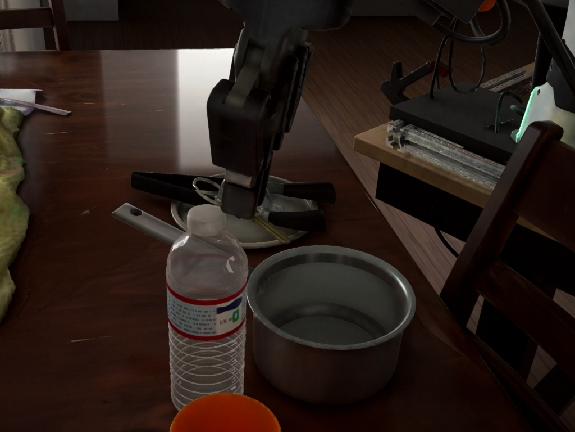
Which is at a greater distance from the camera, the silver saucepan seen at (345,301) or pixel (319,174)? Pixel (319,174)
Camera-to-clear water bottle seen at (209,313) range? Round it. 51 cm
Is pixel (433,261) set back farther from the camera than the keys seen at (272,228)? Yes
does the fork seen at (50,108) exceed 160 cm in distance from the camera No
I need to know which is nearer the camera, pixel (489,201) or pixel (400,128). Pixel (489,201)
How far away does pixel (407,431) sit from the point where this was shot? Round it. 58 cm
